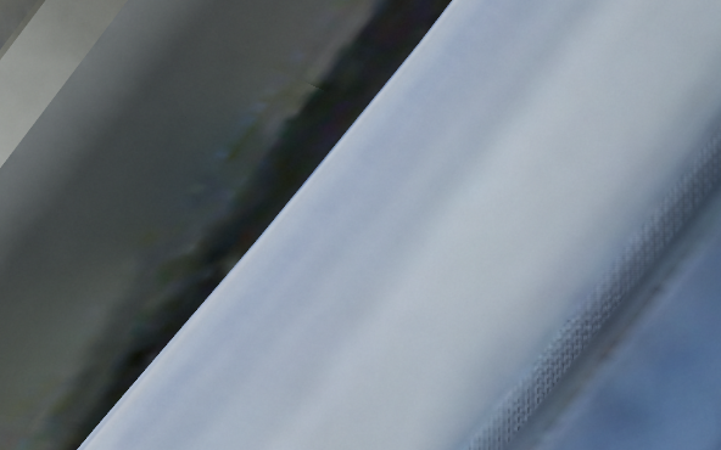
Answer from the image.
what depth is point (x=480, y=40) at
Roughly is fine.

11 centimeters

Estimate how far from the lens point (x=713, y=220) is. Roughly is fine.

12 centimeters

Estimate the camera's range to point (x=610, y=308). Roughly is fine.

12 centimeters

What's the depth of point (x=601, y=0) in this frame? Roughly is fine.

11 centimeters

